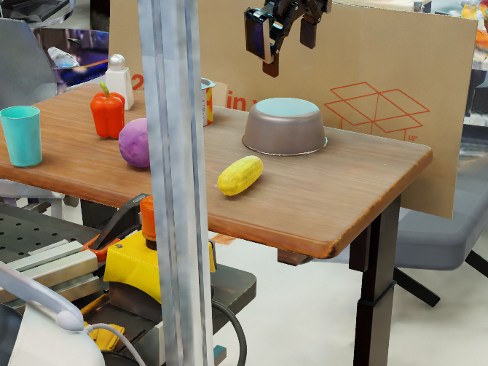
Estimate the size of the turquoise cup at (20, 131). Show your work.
Real size ~ 7.8 cm
Opposite edges: (19, 105), (22, 166)
Size in the image = sqrt((22 - 19)**2 + (166 - 105)**2) = 61 px
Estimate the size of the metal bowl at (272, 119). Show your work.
Real size ~ 10.6 cm
Opposite edges: (245, 127), (323, 127)
Size in the image = 323 - 245 = 78 px
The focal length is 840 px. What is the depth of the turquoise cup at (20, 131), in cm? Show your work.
Distance = focal length * real size / size in the image = 840 * 7.8 / 61 = 107.4 cm
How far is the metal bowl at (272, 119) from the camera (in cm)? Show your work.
Distance = focal length * real size / size in the image = 840 * 10.6 / 78 = 114.2 cm
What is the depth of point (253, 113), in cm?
113.0
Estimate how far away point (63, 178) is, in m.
1.042
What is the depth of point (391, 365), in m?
2.029
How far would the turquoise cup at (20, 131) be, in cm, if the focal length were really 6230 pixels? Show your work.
Distance = focal length * real size / size in the image = 6230 * 7.8 / 61 = 796.6 cm
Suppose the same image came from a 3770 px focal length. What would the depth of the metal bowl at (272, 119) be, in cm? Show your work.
Distance = focal length * real size / size in the image = 3770 * 10.6 / 78 = 512.3 cm
